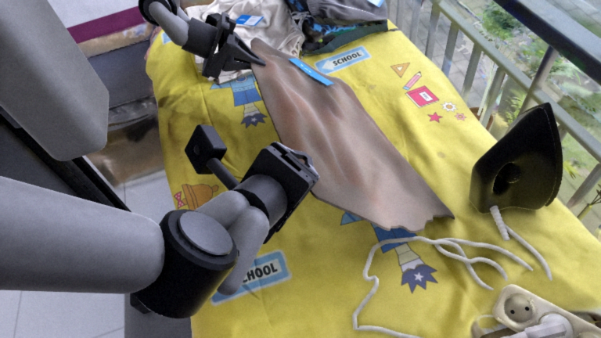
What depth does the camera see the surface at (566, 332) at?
47.3 centimetres
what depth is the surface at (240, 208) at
36.3 centimetres
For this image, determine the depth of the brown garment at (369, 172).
61.4 centimetres
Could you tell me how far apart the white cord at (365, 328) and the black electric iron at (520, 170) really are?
31.9 centimetres
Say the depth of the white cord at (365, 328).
52.9 centimetres
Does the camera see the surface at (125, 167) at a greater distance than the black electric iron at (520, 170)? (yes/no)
yes
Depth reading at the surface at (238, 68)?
67.8 centimetres
